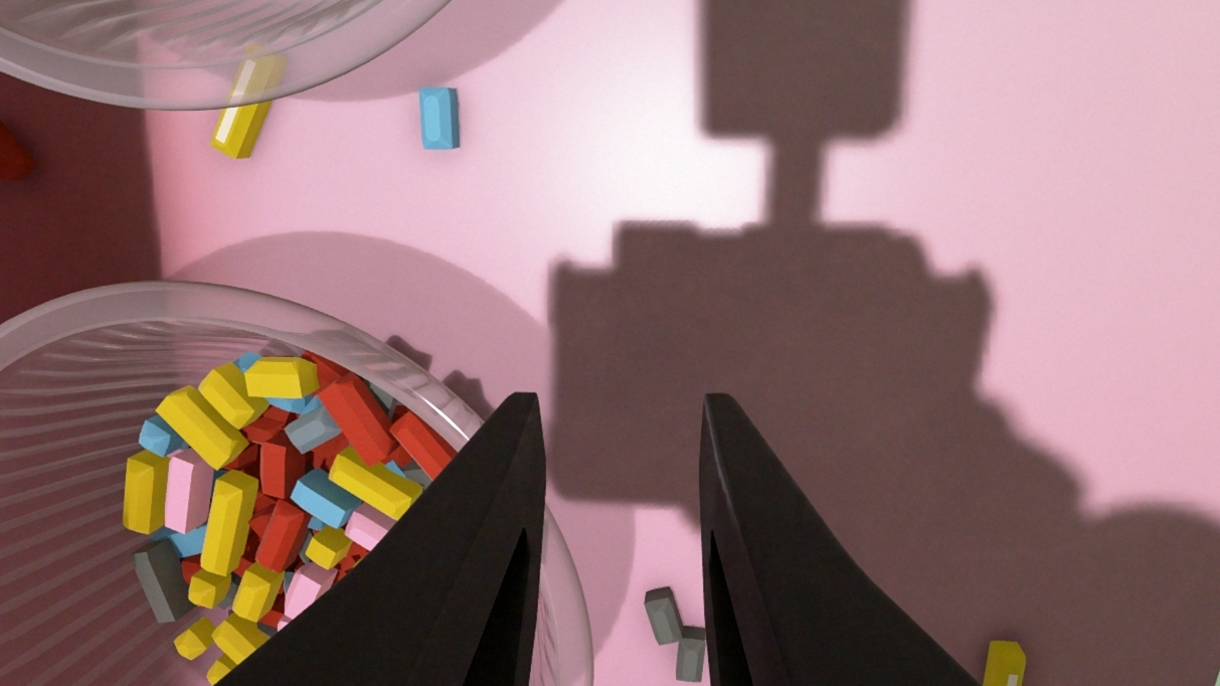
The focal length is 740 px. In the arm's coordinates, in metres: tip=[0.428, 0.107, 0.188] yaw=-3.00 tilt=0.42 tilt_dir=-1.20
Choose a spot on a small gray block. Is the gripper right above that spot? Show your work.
Small gray block: pixel (687, 660)
Going straight down, the gripper lands at: (675, 264)
Error right in the picture ~ 0.005 m
Error up in the picture ~ -0.115 m
Picture right, in the arm's axes = (cos(yaw), sin(yaw)) = (cos(-3.00), sin(-3.00)) = (-0.990, -0.141)
Picture up, in the arm's axes = (-sin(yaw), cos(yaw)) = (0.141, -0.990)
Move = error right * picture right + error up * picture up = 0.005 * (-0.990, -0.141) + (-0.115) * (0.141, -0.990) = (-0.021, 0.113) m
Goal = tip + move = (0.428, 0.107) + (-0.021, 0.113) = (0.407, 0.220) m
Length of the move = sqrt((-0.021)**2 + 0.113**2) = 0.115 m
Lined up (within 0.02 m)? 0.115 >= 0.02, so no
